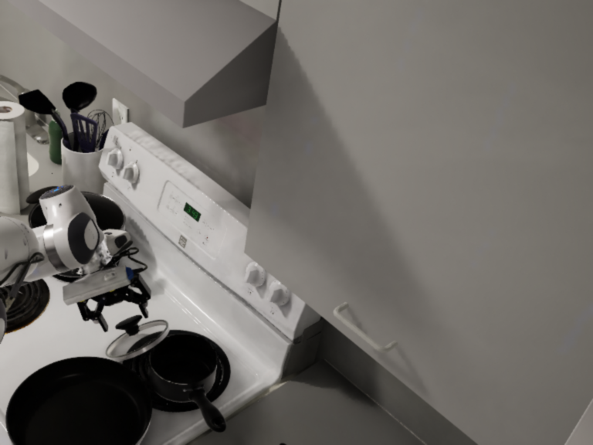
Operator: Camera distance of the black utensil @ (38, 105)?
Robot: 1.85 meters
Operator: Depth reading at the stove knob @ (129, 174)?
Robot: 1.77 meters
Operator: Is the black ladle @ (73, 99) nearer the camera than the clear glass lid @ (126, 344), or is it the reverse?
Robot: the clear glass lid
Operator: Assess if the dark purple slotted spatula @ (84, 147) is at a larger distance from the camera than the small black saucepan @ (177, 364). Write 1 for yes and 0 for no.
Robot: 1
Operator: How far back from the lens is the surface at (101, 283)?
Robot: 1.38 meters
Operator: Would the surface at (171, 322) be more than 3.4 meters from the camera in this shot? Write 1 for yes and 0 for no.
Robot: 0
